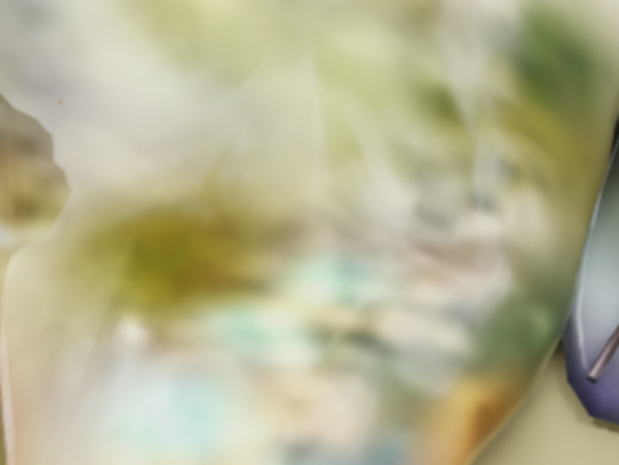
Operator: Could you tell me how far apart the point at (371,349) and the point at (158,203) really are (mm)?
Robot: 36 mm.
Operator: distance from camera to the point at (392,373) (mm)?
Robot: 340 mm.
Operator: How far is the point at (108,16) to the point at (392,373) (mm)?
Robot: 64 mm.
Operator: How far is it from the point at (616,222) over to the point at (604,179) (mm)?
Robot: 6 mm.
Operator: Quick sanity check: the point at (371,349) more than 170 mm out from the camera? (Y/N)
Robot: Y.
Operator: From this vantage point, how far off is the point at (158,203) (mm)?
Robot: 353 mm.
Operator: The point at (616,222) — depth (mm)?
Robot: 362 mm.
